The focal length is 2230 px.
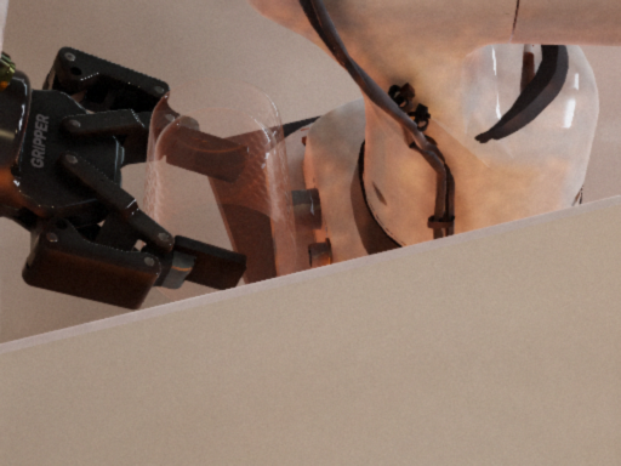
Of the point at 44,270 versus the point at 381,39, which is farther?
the point at 44,270

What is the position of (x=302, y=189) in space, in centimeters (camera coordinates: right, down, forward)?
(-0.4, -2.4, 122.2)

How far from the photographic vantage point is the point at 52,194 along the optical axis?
104.1 cm

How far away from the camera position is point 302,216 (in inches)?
47.73

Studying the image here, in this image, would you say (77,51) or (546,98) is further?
(77,51)

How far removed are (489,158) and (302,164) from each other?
279 millimetres

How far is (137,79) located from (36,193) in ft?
0.347

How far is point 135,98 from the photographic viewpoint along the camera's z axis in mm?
1128

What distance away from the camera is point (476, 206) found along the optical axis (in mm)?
1052

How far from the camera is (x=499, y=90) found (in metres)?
1.021

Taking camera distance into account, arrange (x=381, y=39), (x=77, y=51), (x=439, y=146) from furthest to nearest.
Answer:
(x=77, y=51) → (x=439, y=146) → (x=381, y=39)

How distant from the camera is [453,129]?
1.004 metres

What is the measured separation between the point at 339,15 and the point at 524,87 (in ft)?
0.425

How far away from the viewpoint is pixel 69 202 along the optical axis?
1.043 meters

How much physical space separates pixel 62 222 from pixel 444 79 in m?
0.190

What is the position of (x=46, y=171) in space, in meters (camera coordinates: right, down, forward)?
(-0.124, -0.029, 1.049)

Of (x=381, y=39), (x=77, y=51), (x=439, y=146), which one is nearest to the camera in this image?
(x=381, y=39)

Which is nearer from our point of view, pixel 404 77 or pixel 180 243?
pixel 404 77

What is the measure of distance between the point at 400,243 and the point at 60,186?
6.83 inches

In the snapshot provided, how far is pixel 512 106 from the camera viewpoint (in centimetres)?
102.3

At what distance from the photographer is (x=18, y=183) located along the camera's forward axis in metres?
1.036

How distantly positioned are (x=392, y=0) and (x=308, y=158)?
328 mm

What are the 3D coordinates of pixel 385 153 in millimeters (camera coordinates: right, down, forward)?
(35, -38, 1057)
